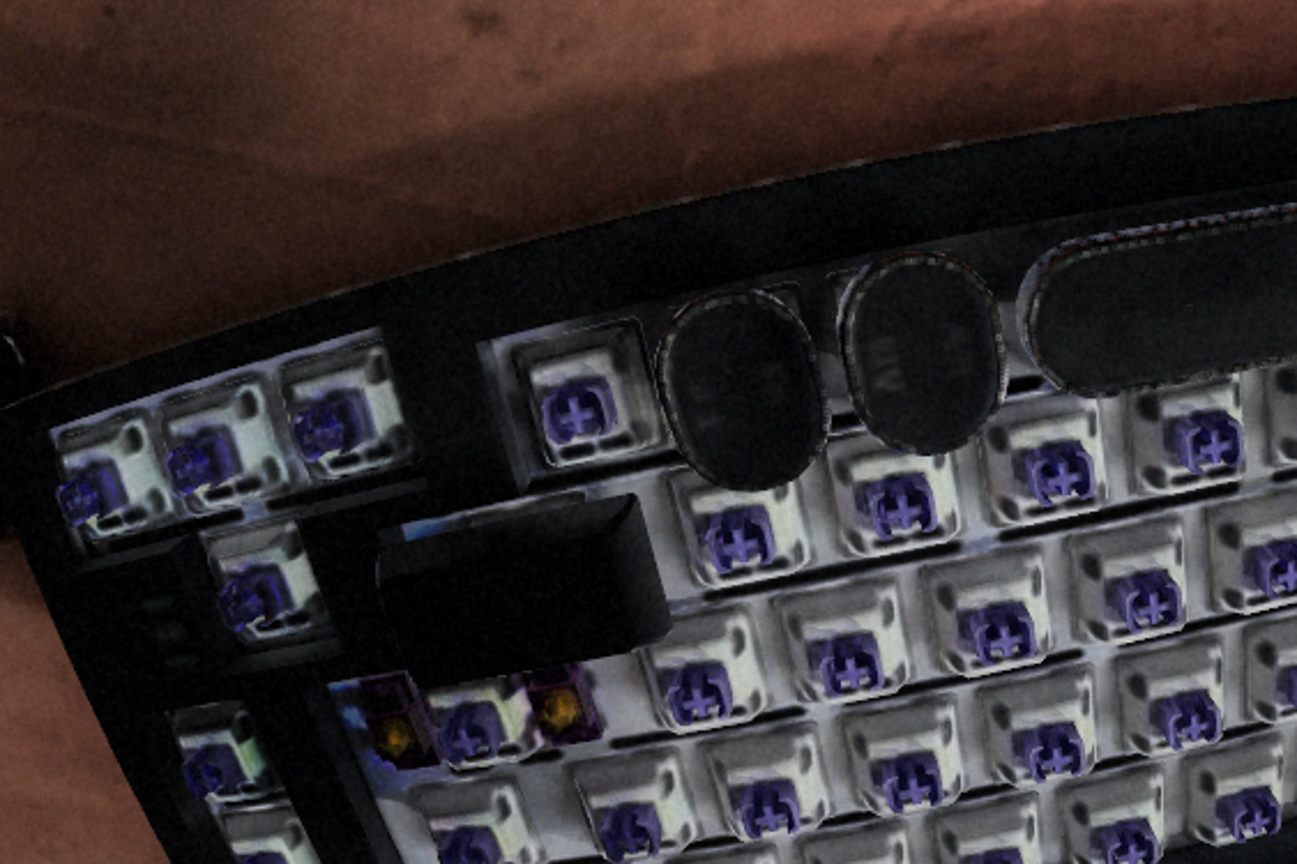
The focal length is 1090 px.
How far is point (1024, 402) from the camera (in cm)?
12.7
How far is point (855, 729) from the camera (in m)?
0.141
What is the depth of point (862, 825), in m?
0.149
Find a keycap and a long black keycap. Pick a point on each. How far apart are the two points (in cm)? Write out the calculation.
Keycap: at (941, 312), depth ≈ 10.8 cm
Long black keycap: at (1208, 286), depth ≈ 10.6 cm
Offset across the image ≈ 2.9 cm
Depth offset = 10.8 - 10.6 = 0.2 cm
Distance = √(offset across the image² + depth offset²) = √(2.9² + 0.2²) = 2.9 cm
